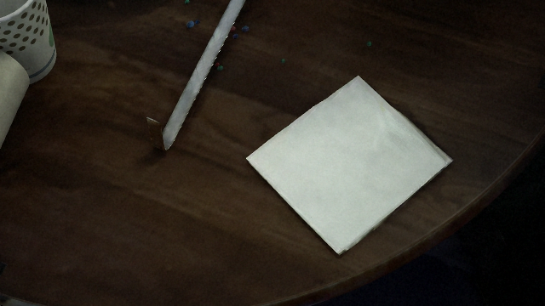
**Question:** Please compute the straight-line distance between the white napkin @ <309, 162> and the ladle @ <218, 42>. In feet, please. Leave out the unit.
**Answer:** 0.4

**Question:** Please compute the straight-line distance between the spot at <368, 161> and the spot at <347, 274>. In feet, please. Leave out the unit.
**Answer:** 0.3

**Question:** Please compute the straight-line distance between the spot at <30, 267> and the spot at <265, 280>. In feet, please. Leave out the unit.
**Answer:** 0.6

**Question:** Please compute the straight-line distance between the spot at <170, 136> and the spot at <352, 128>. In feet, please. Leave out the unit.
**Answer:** 0.5

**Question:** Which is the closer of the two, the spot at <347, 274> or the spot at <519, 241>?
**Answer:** spot at <347, 274>

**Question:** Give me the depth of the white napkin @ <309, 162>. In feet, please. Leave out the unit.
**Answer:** 4.2

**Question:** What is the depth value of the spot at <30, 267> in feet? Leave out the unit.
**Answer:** 4.2

